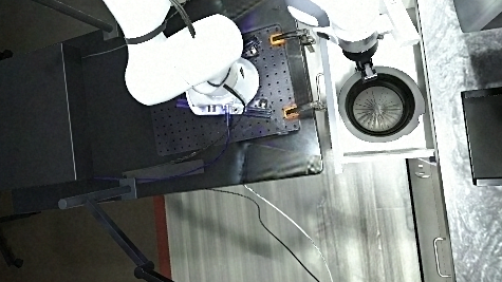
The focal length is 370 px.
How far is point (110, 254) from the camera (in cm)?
215.6
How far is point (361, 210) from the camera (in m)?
1.68
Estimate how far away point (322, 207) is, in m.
1.74
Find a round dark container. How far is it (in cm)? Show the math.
Position in the image: (366, 113)
Edges: (382, 65), (382, 142)
Size in the image = 142 - 65 = 77 px
True size ≈ 18.5 cm
Distance = focal length * true size / size in the image = 370 * 18.5 / 77 = 88.9 cm
